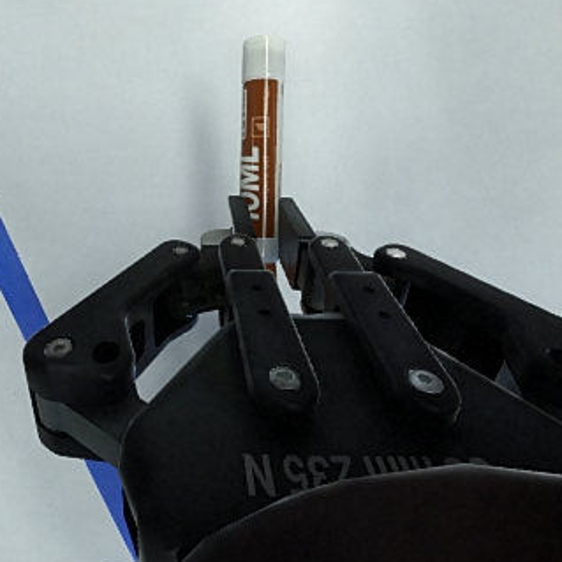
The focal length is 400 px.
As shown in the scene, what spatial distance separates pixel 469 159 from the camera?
0.290 m

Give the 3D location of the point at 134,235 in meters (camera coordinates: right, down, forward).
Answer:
(-0.105, -0.033, 0.259)

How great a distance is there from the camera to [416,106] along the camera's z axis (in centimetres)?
26.6

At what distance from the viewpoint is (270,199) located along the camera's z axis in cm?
15.9

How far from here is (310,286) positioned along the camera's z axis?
0.449ft

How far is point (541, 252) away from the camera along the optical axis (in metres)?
0.334

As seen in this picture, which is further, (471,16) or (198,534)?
(471,16)

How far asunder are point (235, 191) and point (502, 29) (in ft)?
0.623

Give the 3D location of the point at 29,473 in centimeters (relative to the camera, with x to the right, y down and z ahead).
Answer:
(-21.6, 15.8, 32.7)

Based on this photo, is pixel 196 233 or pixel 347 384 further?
pixel 196 233

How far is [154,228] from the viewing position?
26.0 centimetres

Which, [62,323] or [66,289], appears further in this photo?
[66,289]

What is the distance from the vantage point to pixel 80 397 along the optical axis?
0.078 meters

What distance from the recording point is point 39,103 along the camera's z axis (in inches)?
8.11

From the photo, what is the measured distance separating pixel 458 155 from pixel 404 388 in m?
0.247

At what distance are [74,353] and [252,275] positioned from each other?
4.6 centimetres

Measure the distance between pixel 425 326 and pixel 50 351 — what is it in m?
0.109
